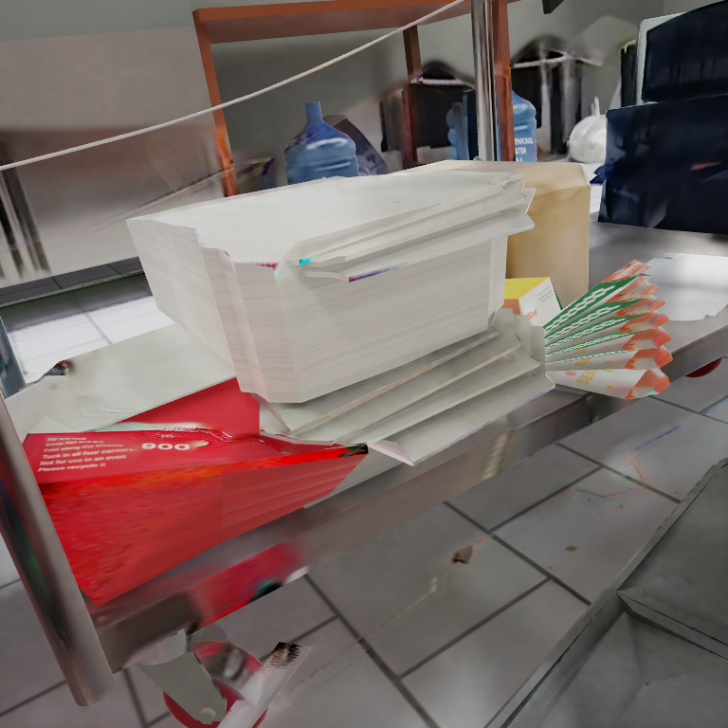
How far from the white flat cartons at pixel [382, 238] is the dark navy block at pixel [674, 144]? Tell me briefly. About 960 mm, straight-line.
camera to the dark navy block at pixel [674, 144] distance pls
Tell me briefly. 1163 mm or so.
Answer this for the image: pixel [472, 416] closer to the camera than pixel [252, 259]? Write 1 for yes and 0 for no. 0
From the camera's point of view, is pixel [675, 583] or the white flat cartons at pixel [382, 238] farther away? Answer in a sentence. I think the white flat cartons at pixel [382, 238].
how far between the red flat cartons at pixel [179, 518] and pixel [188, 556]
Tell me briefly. About 59 mm, straight-line.
